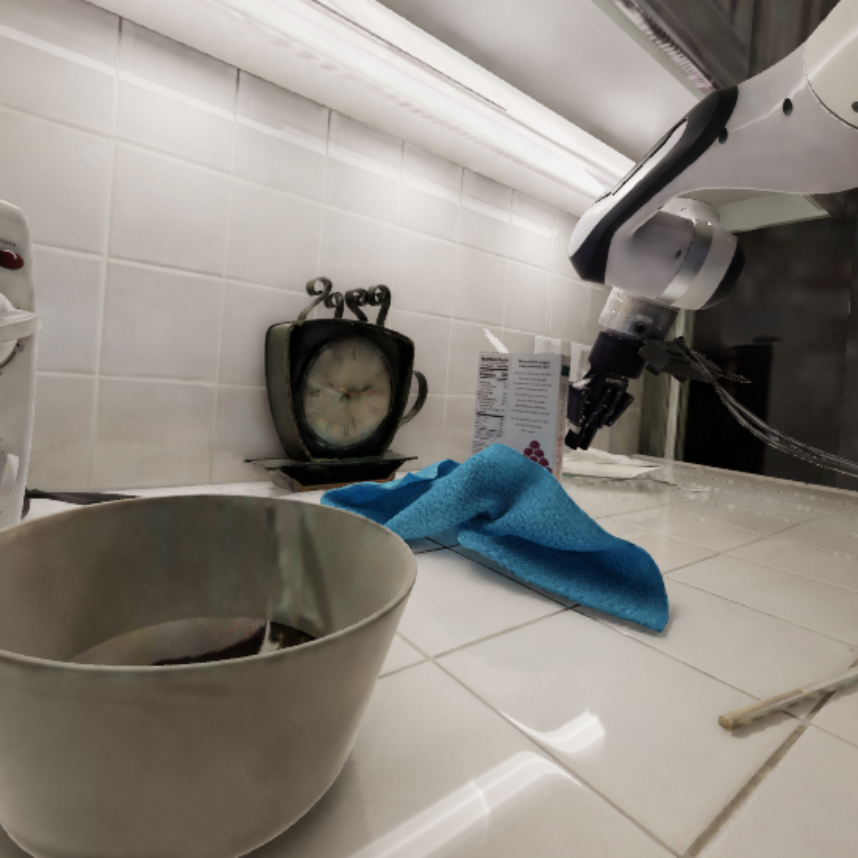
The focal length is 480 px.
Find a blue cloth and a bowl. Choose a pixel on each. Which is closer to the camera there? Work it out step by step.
Blue cloth: pixel (586, 571), depth ≈ 33.8 cm
Bowl: pixel (241, 700), depth ≈ 10.6 cm
Depths: 10.6 < 33.8
Closer: bowl
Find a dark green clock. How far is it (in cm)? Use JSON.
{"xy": [355, 377], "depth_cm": 56.7}
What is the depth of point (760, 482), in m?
0.823
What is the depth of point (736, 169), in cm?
37.9
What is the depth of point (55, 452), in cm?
44.3
